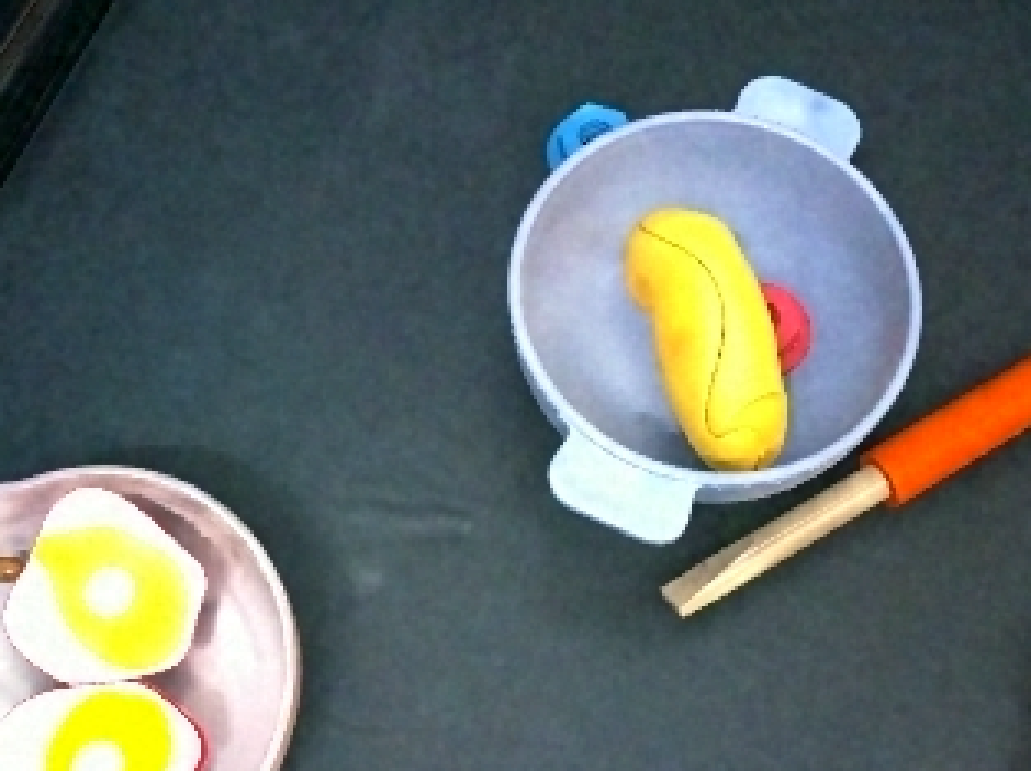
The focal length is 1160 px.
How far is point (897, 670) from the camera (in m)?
0.345
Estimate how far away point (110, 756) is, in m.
0.300
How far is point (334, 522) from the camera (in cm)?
35.4
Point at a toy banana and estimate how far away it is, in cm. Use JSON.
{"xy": [703, 317], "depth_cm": 33.4}
